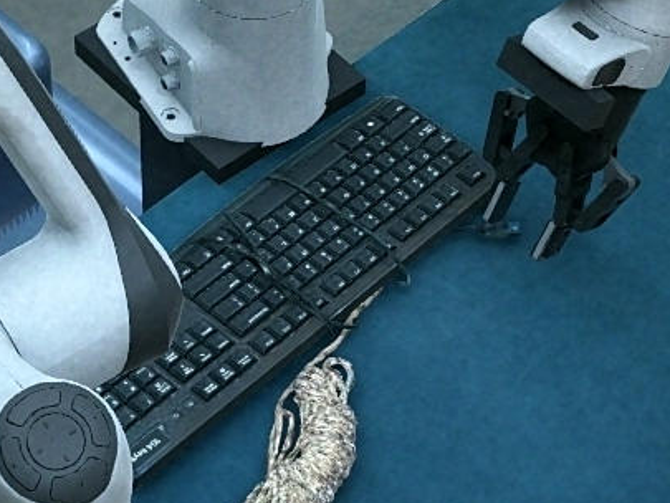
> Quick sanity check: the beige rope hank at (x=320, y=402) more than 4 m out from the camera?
No.
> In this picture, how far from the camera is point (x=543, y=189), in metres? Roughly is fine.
1.9
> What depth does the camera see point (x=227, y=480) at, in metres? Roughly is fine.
1.7
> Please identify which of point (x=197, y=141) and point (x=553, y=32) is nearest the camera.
point (x=553, y=32)
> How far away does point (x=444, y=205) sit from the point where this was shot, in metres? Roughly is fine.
1.8
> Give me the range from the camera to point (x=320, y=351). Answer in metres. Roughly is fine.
1.8
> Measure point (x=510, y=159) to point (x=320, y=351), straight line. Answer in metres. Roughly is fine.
0.2
